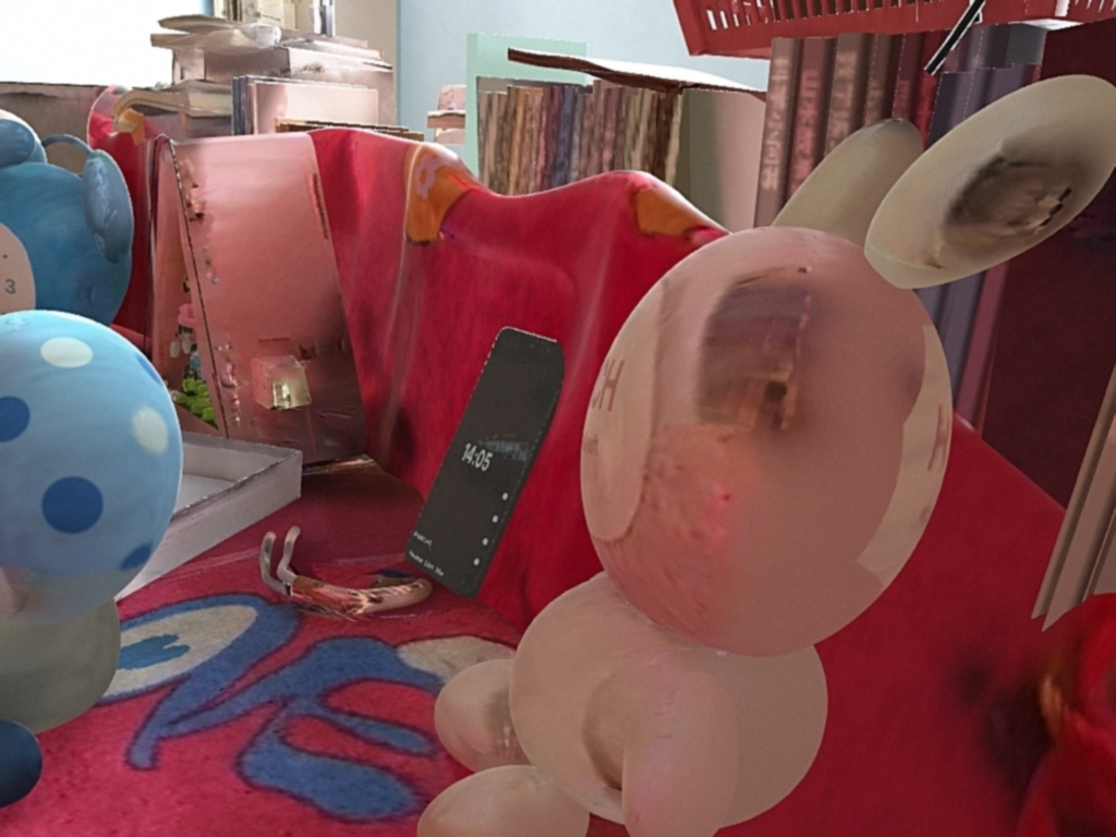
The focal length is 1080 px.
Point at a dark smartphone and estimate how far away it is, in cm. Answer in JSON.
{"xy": [500, 450], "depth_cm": 59.3}
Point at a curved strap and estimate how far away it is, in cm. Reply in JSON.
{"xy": [298, 582], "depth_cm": 54.8}
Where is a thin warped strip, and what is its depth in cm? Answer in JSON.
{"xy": [607, 68], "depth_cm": 64.0}
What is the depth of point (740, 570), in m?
0.320
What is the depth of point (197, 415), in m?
0.803
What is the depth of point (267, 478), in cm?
67.4
